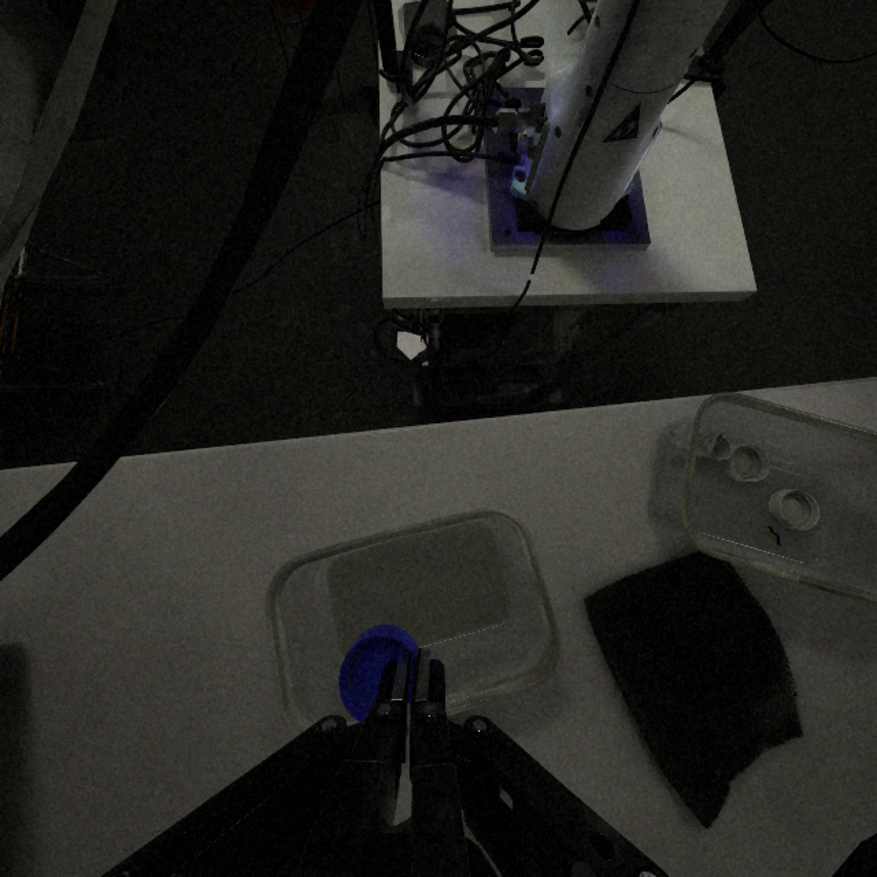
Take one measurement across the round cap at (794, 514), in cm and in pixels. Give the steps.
Physical size ≈ 3.3 cm
Opposite edges: (794, 489), (794, 528)
Size in pixels = 528 - 489 = 39 px
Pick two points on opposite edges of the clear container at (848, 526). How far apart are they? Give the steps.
Physical size ≈ 11.8 cm
Opposite edges: (754, 569), (799, 409)
Size in pixels = √((799 - 754)² + (569 - 409)²) = 166 px
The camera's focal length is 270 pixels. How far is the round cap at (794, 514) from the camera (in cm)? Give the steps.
Distance from the camera = focal length · physical size / size in pixels = 270 · 3.3 / 39 = 22.8 cm
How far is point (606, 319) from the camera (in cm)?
123.4
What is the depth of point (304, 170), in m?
1.34
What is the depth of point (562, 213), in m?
0.40
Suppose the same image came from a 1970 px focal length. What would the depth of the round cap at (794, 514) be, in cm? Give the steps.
Distance from the camera = focal length · physical size / size in pixels = 1970 · 3.3 / 39 = 166.7 cm
